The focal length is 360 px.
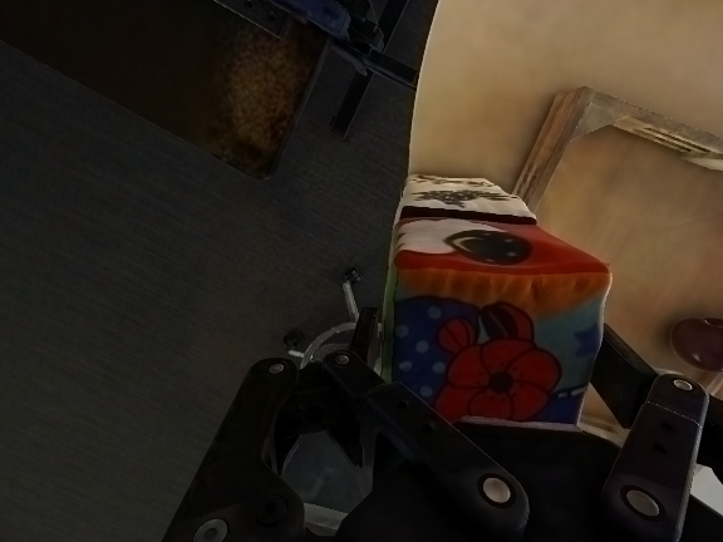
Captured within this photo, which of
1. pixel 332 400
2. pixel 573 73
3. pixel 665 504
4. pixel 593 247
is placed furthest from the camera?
pixel 593 247

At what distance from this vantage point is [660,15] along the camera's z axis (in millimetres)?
274

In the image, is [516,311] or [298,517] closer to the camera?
[298,517]

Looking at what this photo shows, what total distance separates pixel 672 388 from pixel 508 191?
0.270 m

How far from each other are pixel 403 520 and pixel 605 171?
35.6 centimetres

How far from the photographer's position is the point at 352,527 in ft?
0.222

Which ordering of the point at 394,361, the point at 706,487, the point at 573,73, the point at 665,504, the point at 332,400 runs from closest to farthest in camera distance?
the point at 665,504, the point at 332,400, the point at 394,361, the point at 573,73, the point at 706,487

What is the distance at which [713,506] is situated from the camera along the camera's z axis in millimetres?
429

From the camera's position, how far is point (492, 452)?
0.082 m

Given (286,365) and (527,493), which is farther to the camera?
(286,365)

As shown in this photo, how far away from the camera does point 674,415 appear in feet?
0.271

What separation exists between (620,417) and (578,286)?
0.046 m

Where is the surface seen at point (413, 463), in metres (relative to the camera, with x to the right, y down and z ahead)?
(0.012, 0.041, 0.077)

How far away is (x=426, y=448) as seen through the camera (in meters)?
0.075

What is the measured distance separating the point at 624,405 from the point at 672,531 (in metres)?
0.067

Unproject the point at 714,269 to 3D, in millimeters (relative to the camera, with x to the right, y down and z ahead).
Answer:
(345, -2, 329)

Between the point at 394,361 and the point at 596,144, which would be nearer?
the point at 394,361

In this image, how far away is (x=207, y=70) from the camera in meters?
0.404

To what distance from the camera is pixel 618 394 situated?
0.120 metres

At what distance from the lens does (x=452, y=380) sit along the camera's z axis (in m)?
0.136

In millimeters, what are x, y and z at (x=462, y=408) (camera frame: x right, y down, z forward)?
(40, 53, 140)

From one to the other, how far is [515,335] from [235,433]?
0.304 ft
